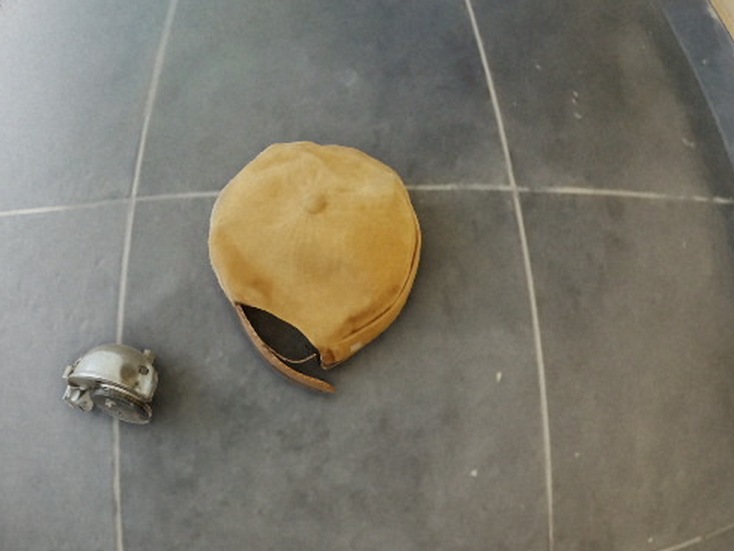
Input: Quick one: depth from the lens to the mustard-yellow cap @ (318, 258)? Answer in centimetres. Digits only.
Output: 37.0
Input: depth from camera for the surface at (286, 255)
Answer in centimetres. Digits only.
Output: 37.0
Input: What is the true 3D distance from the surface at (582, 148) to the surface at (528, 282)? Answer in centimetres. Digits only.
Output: 19.1
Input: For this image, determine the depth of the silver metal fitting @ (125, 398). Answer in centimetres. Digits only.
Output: 35.0
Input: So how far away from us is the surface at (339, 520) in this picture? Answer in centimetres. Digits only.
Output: 38.4
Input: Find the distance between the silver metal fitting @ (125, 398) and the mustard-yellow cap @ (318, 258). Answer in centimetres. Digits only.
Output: 19.6
